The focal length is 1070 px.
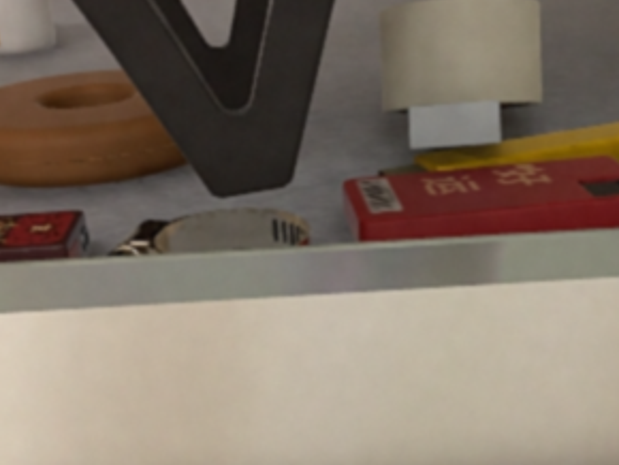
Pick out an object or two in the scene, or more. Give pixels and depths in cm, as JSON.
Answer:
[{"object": "white rectangular block", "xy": [449, 124], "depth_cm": 27.2}, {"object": "white tape roll", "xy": [491, 45], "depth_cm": 30.9}]

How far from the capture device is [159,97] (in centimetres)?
18.3

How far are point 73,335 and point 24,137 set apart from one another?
6.59 inches

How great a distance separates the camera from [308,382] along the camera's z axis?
0.146m

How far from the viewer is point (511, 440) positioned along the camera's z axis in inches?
5.88

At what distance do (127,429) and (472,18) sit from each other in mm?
196

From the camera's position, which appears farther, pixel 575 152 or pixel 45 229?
pixel 575 152

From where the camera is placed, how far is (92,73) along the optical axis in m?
0.368

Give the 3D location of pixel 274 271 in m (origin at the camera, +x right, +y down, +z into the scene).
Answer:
(-0.005, 0.005, 0.141)

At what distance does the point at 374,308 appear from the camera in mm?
142

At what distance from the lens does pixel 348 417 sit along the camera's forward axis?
0.485 ft

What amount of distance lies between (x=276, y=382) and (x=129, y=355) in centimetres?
2.0

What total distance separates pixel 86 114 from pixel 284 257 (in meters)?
0.187

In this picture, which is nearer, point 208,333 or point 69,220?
point 208,333

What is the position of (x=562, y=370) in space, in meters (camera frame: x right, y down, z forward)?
(0.035, 0.019, 0.146)

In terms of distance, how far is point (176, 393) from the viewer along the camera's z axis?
0.146 metres

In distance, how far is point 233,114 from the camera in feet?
0.617

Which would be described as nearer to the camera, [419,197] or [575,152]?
[419,197]
